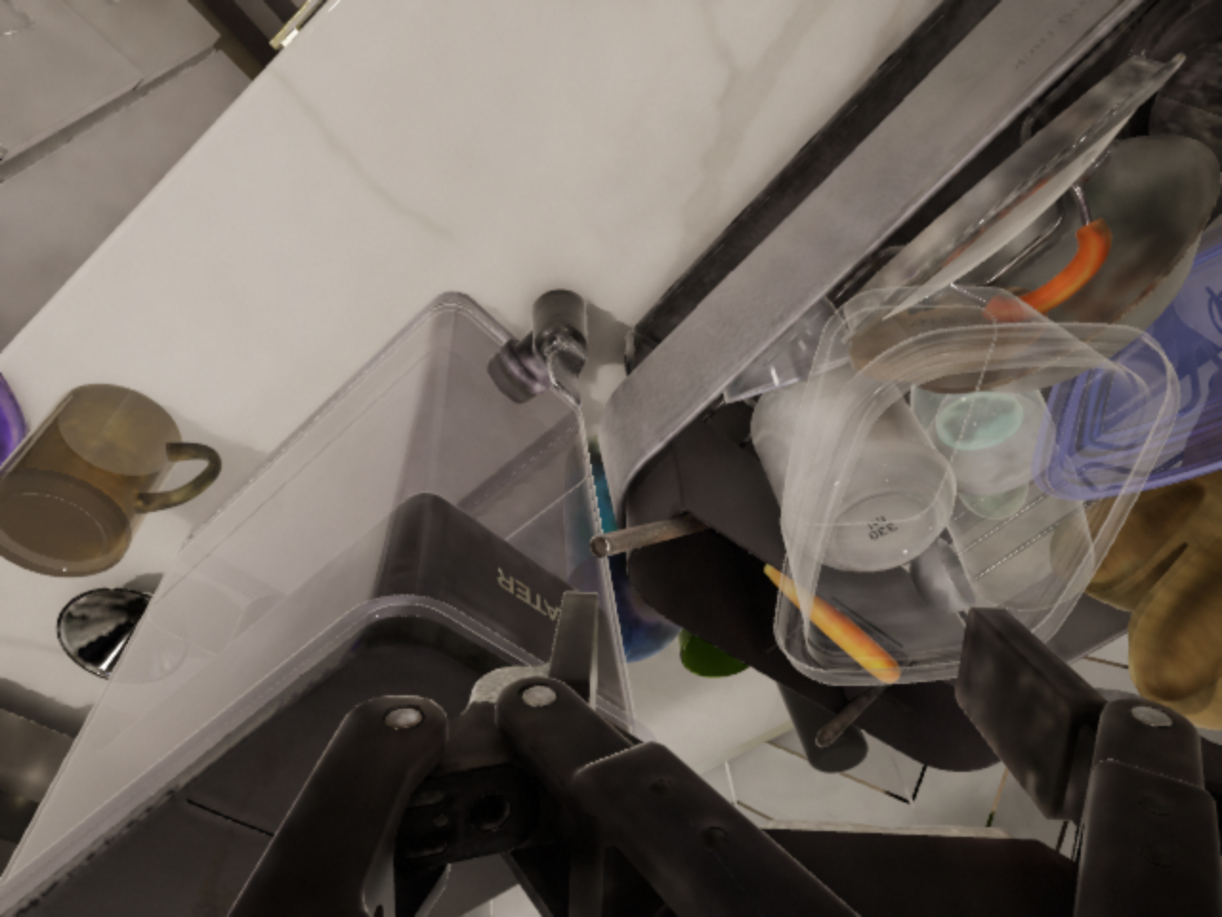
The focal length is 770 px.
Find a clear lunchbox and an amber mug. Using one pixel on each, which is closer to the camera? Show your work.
Clear lunchbox: at (1045, 524), depth: about 29.0 cm
Amber mug: at (81, 444), depth: about 39.7 cm
Depths: 29.0 < 39.7
Closer to the camera: clear lunchbox
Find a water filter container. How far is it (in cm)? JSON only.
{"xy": [485, 535], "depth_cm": 28.6}
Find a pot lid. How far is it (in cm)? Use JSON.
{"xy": [959, 228], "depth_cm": 26.1}
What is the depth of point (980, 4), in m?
0.359
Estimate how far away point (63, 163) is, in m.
0.665
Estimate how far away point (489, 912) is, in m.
0.801
